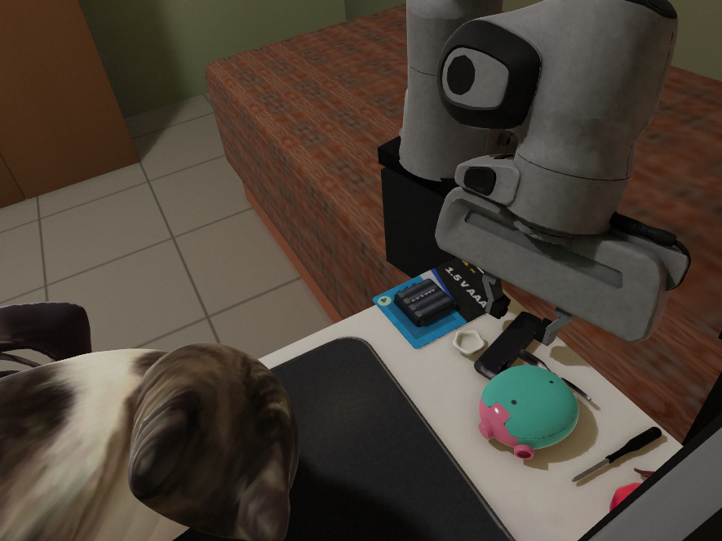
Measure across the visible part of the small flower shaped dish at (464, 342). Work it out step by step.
Real size ≈ 3.0 cm
Edges: (452, 342), (484, 342)
Size in the image = 484 − 452 = 32 px
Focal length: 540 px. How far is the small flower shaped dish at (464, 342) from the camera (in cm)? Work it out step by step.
Depth = focal length × real size / size in the image = 540 × 3.0 / 32 = 50.6 cm
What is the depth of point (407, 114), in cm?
72.0
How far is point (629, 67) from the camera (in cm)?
36.6
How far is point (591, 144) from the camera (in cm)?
39.5
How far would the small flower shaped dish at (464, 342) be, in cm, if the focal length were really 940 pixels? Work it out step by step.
Depth = focal length × real size / size in the image = 940 × 3.0 / 32 = 88.1 cm
